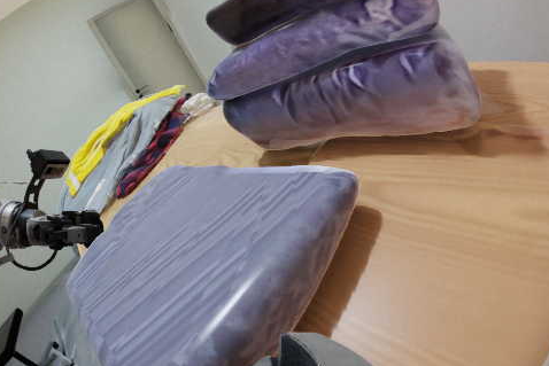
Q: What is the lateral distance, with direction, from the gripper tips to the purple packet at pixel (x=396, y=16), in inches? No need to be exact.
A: right 4
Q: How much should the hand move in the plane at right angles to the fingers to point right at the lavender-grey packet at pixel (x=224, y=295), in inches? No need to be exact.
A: left 1, then up 1
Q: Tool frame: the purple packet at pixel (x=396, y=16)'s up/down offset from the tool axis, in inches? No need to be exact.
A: up 8
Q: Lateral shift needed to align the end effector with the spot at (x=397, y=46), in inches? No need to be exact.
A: right 5
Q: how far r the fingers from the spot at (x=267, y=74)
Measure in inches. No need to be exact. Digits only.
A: 10
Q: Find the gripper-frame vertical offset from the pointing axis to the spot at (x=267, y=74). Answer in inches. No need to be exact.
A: up 7
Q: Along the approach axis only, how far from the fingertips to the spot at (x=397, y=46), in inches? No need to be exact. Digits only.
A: 4
